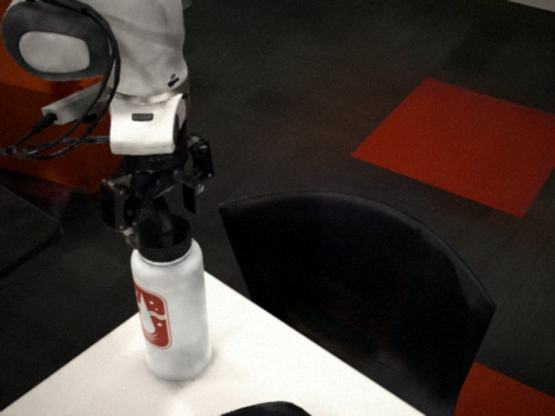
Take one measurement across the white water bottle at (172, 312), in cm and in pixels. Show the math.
Real size ≈ 8.8 cm
Edge pixels: (140, 318), (207, 306)
Size in the image = √((207 − 140)² + (318 − 306)²) = 68 px
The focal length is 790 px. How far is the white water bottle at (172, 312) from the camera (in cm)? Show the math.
Distance from the camera = focal length × real size / size in the image = 790 × 8.8 / 68 = 102.2 cm
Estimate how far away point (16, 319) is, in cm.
216.5
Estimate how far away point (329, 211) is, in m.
1.31
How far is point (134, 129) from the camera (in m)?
0.80
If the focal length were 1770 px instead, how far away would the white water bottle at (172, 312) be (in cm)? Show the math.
Distance from the camera = focal length × real size / size in the image = 1770 × 8.8 / 68 = 229.1 cm
